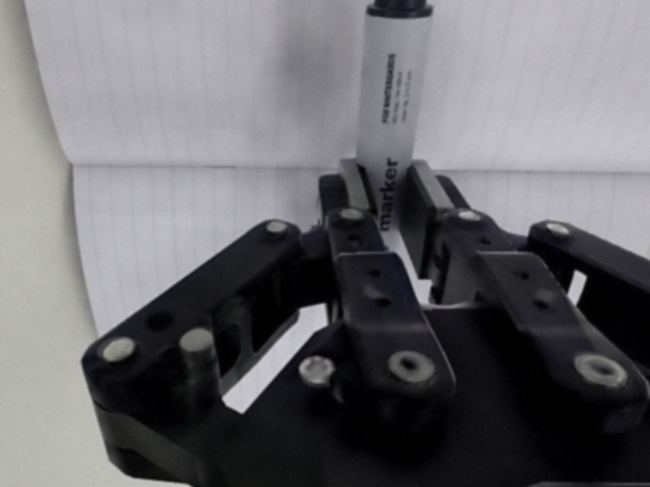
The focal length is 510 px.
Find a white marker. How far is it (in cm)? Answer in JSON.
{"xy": [398, 34], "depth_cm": 13.0}
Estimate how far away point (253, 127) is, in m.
0.181
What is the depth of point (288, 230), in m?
0.118
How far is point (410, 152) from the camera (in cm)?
15.1
